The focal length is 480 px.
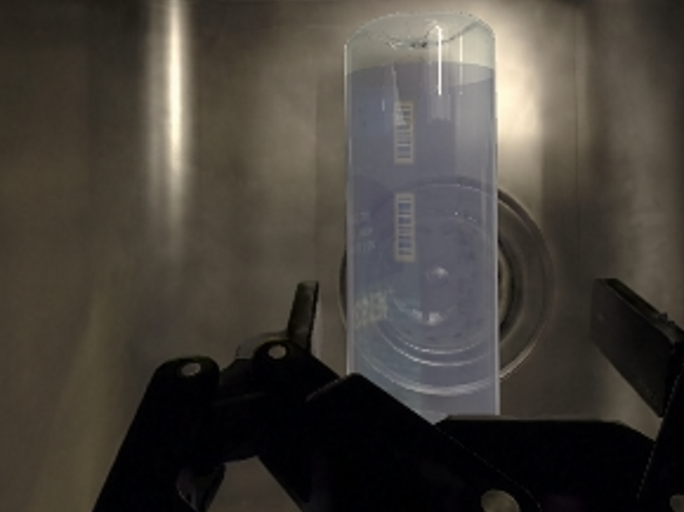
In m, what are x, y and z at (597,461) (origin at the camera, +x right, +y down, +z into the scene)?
(0.042, 0.031, 0.090)

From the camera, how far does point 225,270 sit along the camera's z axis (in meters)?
0.275

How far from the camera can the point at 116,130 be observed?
234 mm

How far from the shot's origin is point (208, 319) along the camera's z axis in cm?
28.0

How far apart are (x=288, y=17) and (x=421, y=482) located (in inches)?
9.39

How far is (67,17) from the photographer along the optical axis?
0.185 metres

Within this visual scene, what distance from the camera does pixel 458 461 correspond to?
0.269 ft

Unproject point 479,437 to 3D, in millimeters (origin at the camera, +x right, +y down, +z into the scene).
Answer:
(24, 29, 96)

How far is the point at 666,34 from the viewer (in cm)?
22.6

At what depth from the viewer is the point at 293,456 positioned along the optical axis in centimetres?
12.1

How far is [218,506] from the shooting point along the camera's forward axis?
0.302m
